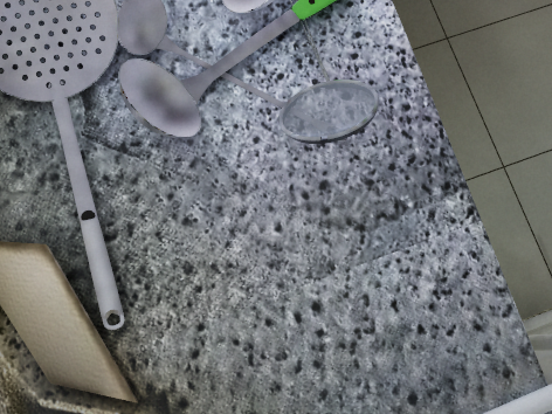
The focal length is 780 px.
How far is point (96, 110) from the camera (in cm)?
75.5
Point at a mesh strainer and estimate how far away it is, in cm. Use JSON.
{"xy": [342, 109], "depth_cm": 74.8}
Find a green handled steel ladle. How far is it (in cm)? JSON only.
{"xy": [153, 103], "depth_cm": 74.6}
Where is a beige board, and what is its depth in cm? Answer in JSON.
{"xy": [63, 346], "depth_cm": 67.6}
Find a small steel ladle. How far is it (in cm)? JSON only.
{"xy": [151, 28], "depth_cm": 77.6}
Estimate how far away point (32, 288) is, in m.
0.68
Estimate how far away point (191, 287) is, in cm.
71.7
